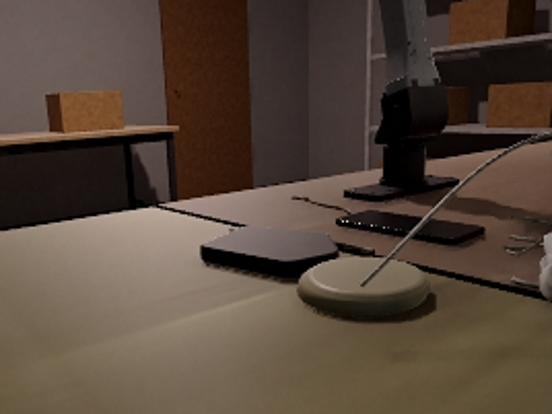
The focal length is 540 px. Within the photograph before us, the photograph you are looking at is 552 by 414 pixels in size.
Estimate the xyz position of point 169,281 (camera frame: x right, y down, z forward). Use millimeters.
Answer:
(-97, 67, 472)

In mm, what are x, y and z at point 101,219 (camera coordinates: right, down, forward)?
(-249, 19, 739)

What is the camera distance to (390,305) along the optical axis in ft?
1.275

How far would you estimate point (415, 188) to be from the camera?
0.831 meters

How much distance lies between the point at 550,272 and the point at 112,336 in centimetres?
31.8

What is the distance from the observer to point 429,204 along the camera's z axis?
0.768 m

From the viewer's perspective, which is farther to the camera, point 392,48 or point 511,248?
point 392,48

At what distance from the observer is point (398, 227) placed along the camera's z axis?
0.608 meters

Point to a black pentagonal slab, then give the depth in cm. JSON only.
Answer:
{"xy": [231, 250], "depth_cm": 50.9}

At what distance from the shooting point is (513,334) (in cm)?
36.2

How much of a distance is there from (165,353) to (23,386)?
87 mm

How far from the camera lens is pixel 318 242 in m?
0.532

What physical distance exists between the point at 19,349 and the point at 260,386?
168 mm

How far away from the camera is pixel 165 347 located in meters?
0.342

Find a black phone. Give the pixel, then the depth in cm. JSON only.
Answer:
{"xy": [400, 229], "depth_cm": 59.8}

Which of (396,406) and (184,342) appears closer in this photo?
(396,406)

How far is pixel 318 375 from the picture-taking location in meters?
0.307

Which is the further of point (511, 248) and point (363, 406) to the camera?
point (511, 248)

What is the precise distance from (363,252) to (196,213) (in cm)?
29.2
